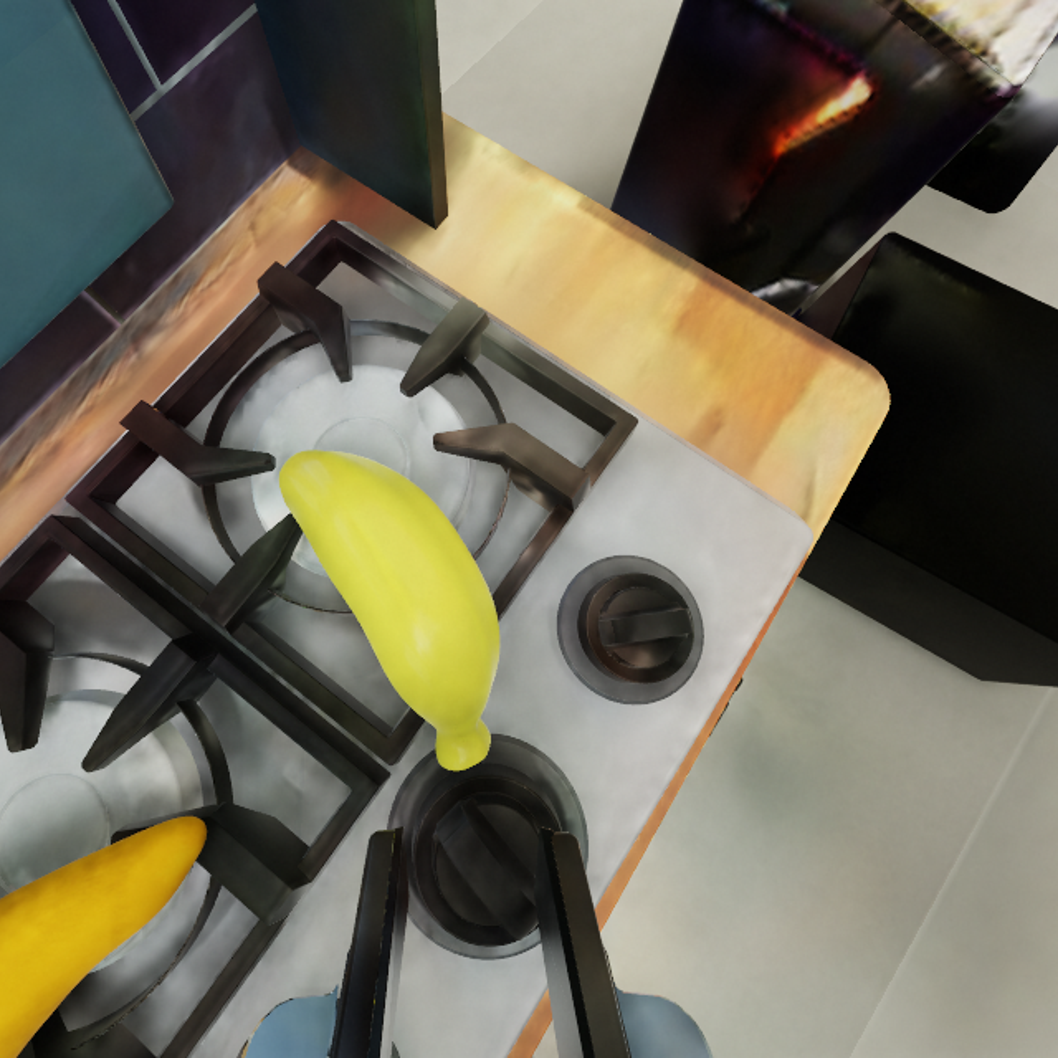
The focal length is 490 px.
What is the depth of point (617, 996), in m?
0.076
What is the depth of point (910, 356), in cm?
62.1
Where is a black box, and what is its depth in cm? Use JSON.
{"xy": [1022, 432], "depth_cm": 59.9}
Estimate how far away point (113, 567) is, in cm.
15.3
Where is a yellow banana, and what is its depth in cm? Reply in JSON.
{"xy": [443, 622], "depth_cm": 10.9}
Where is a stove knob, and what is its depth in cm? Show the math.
Location: (647, 620)
Opposite edges: (577, 629), (693, 629)
Span in the image = 693 − 577 = 116 px
Physical span ≈ 3.4 cm
Depth = focal length × physical span ÷ span in the image = 490 × 3.4 ÷ 116 = 14.4 cm
